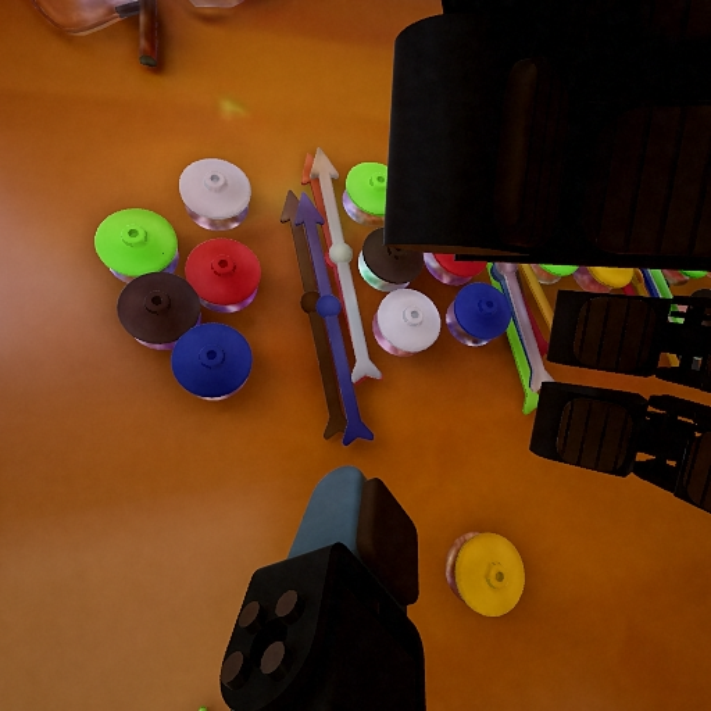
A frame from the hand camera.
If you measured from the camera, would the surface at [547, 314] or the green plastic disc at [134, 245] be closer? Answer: The green plastic disc at [134, 245] is nearer the lens.
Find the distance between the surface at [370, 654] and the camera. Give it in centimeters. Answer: It's about 6.3 centimeters away.
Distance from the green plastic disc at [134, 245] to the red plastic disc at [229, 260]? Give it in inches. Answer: About 1.2 inches.
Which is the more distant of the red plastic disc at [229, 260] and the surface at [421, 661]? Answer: The red plastic disc at [229, 260], I'd say.
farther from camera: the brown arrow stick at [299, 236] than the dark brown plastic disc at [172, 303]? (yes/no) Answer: Yes.
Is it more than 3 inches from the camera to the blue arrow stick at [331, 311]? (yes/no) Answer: Yes.
